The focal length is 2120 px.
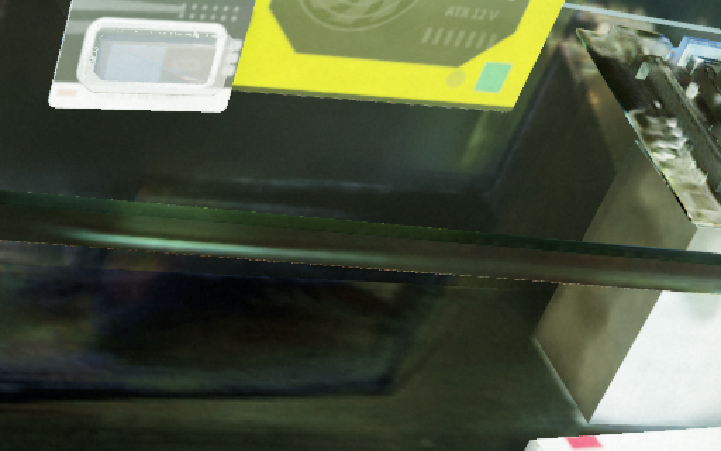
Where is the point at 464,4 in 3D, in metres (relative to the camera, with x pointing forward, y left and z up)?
(1.130, -0.055, 0.117)

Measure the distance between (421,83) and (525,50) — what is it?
0.06 m

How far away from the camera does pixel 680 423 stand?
1.47 metres

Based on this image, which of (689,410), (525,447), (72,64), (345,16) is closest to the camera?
(72,64)

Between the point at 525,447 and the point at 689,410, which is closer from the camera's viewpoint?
the point at 525,447

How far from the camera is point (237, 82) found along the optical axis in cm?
110.3

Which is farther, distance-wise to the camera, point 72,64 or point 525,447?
point 525,447

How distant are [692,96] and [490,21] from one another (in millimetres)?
195

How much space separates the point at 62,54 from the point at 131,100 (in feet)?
0.16

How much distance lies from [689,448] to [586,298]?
12.3cm

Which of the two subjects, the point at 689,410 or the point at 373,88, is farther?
the point at 689,410

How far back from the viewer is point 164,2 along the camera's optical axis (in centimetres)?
103.3

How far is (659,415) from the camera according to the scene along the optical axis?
1459mm

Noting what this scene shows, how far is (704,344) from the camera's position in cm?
142.6

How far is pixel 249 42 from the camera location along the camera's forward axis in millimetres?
1089

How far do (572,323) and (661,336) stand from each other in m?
0.08

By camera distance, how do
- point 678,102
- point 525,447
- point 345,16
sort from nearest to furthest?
point 345,16 < point 678,102 < point 525,447

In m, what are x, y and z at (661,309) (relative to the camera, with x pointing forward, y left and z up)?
(1.385, -0.196, -0.055)

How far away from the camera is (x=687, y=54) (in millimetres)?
1314

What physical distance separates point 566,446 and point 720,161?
0.828 ft

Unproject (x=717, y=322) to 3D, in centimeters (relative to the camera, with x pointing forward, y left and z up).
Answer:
(141.5, -23.8, -6.4)

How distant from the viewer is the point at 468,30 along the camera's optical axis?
3.750 feet

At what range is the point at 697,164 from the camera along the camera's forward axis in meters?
1.22
